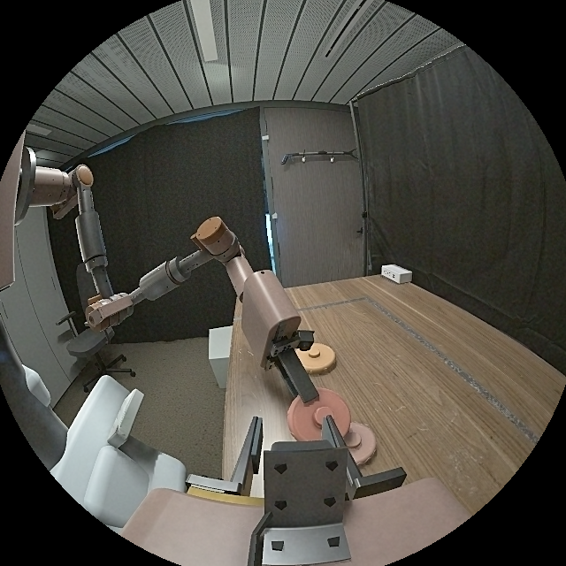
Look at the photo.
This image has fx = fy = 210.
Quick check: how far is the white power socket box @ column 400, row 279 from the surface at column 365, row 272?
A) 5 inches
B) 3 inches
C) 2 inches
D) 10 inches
D)

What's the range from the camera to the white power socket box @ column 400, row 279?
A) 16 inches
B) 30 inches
B)

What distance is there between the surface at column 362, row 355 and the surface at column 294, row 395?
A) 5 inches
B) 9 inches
B)

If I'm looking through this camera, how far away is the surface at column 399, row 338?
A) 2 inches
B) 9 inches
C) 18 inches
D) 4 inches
C)

